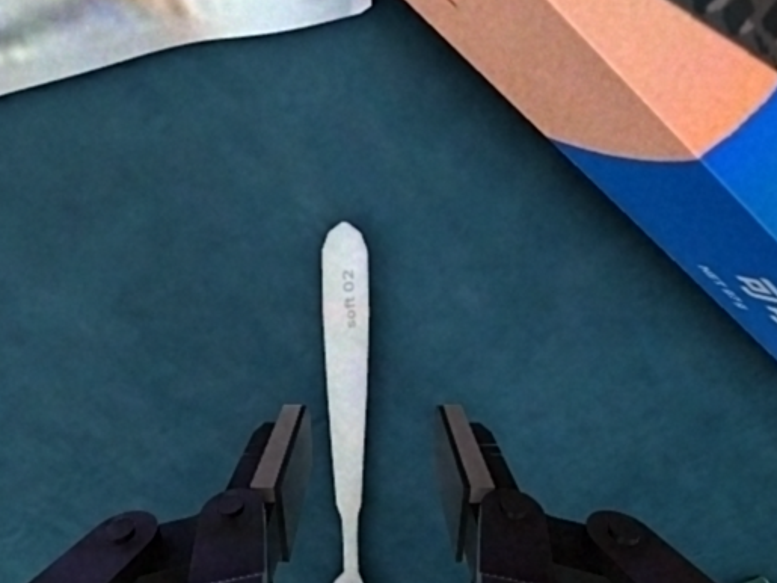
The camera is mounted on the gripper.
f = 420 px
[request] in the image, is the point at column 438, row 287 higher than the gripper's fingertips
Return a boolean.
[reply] true
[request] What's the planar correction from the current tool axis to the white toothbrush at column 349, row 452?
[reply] left by 0.9 cm; down by 2.9 cm
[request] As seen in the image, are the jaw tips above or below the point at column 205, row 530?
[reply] above
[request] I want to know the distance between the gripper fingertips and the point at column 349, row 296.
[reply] 4.8 cm
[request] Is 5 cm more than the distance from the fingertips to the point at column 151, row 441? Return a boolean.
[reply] false
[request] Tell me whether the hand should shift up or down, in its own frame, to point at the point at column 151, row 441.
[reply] down
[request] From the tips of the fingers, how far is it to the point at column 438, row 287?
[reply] 5.9 cm
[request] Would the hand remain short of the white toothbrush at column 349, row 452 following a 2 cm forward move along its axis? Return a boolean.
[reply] true
